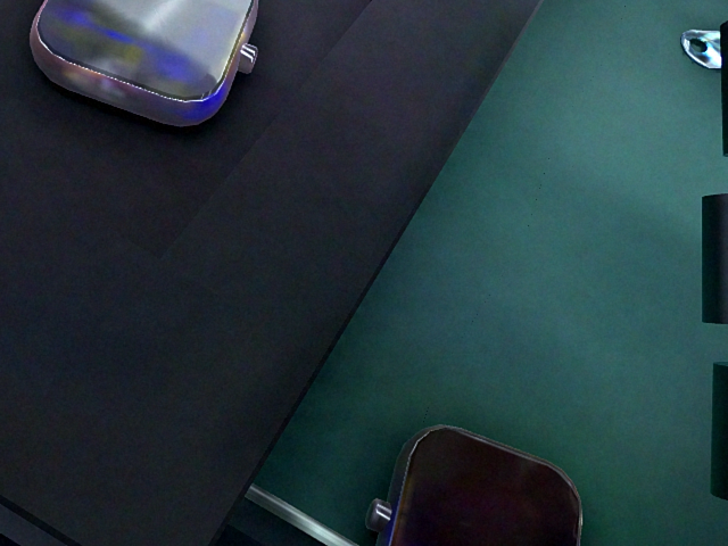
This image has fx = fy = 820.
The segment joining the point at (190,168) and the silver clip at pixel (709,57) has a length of 0.179 metres.
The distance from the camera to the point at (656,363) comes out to 0.200 metres.
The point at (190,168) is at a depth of 0.165 metres.
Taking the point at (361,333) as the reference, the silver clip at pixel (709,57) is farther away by 0.082 metres.
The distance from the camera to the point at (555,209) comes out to 0.213 metres.
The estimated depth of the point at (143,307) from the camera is 0.135 metres.
